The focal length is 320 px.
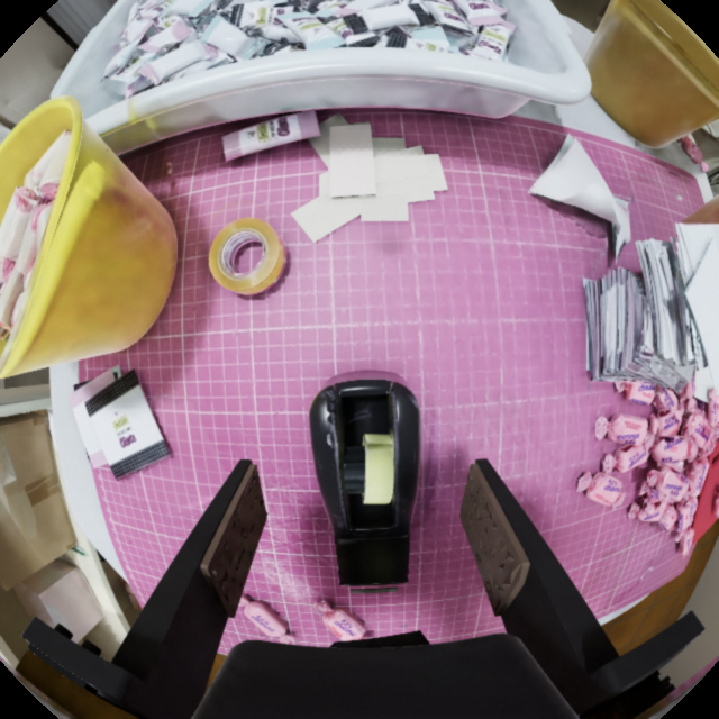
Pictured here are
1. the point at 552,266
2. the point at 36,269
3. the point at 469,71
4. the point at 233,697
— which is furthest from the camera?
the point at 552,266

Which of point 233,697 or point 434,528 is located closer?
point 233,697

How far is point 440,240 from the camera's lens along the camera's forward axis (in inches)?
7.23

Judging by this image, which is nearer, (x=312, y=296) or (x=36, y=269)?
(x=36, y=269)

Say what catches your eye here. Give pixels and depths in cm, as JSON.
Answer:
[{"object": "black tape dispenser", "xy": [367, 524], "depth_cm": 13.2}, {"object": "curled white paper", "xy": [581, 173], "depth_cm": 16.2}, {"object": "yellow bucket", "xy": [90, 303], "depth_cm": 11.3}, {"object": "yellowish tape roll", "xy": [221, 257], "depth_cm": 17.0}]

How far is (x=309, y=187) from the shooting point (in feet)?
0.606

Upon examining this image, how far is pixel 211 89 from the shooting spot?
4.52 inches

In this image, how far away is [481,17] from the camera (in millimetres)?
130

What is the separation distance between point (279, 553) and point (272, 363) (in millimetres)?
132

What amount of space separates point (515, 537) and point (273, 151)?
0.795ft

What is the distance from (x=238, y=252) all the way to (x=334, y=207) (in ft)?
0.217

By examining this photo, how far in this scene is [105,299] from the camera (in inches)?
4.83

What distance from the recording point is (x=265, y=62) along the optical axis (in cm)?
11.2

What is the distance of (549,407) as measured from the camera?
7.25 inches

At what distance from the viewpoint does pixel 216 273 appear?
0.559ft

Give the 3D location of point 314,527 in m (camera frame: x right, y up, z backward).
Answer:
(-0.030, -0.110, -0.190)

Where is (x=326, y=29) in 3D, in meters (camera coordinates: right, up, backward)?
(-0.023, 0.228, -0.139)

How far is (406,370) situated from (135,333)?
17.3 cm
